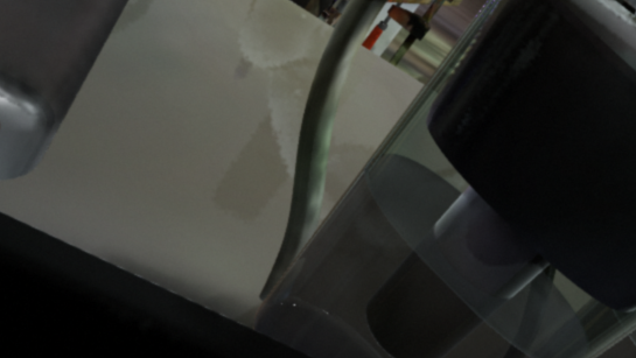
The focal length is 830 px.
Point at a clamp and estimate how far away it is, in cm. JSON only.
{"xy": [421, 23], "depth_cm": 162.5}
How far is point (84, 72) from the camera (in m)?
0.82
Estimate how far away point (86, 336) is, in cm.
29.1
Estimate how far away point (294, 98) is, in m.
0.73
